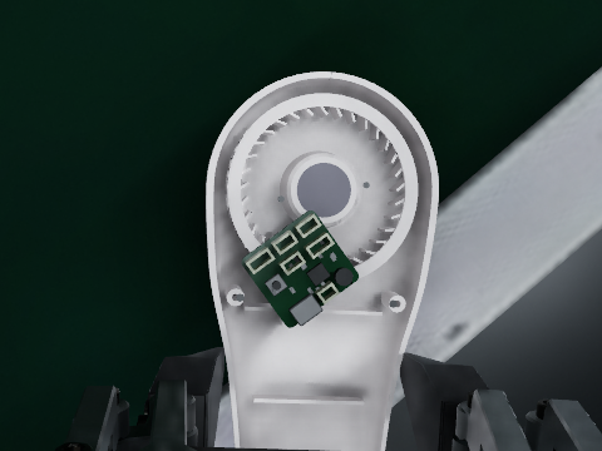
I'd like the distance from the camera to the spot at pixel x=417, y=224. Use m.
0.236 m.
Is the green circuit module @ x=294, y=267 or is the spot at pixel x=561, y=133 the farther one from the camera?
The spot at pixel x=561, y=133.
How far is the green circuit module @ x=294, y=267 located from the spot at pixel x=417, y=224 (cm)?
4.1 cm.
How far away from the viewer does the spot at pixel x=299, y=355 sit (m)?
0.237 m.
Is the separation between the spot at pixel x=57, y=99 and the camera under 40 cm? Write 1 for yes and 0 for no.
1
